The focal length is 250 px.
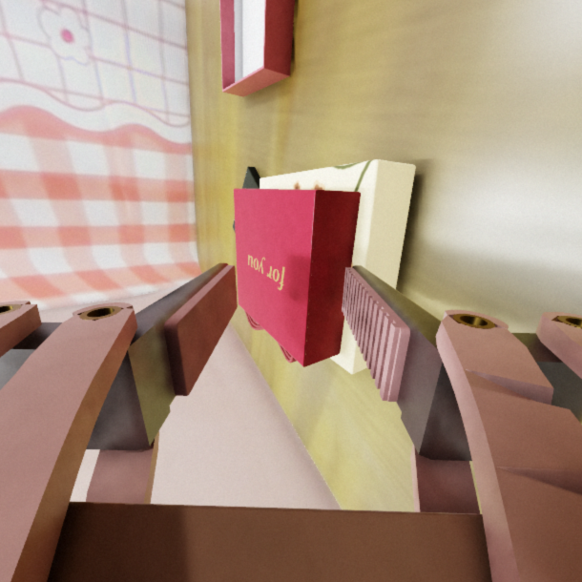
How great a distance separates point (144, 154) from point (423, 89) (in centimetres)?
42.4

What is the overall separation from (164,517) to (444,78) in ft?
0.497

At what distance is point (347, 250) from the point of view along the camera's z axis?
116mm

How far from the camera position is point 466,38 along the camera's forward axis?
0.318 ft

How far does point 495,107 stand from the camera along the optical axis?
0.303 feet

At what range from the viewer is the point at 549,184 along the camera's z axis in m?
0.084

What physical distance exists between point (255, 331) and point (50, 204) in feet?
1.158

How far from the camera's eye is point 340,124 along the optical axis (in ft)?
0.505

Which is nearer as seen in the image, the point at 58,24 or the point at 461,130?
the point at 461,130

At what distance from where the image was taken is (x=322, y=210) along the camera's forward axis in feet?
0.332

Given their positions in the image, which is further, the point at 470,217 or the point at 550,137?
the point at 470,217

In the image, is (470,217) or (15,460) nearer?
(15,460)

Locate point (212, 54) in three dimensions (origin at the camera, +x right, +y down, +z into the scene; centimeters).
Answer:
(-9.1, -27.1, 29.8)

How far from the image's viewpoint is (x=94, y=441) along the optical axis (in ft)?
0.156

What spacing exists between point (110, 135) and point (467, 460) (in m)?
0.498

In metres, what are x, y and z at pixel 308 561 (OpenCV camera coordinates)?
(0.001, 0.019, 0.017)

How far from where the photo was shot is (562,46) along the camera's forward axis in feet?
0.255
